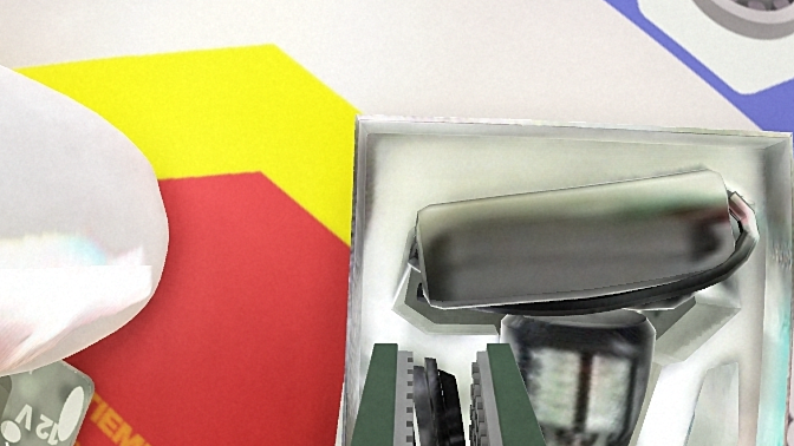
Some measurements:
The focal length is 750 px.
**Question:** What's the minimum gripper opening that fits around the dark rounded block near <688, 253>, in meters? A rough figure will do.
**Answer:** 0.03

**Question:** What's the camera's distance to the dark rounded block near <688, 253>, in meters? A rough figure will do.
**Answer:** 0.16

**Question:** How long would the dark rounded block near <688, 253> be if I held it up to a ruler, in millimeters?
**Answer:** 77

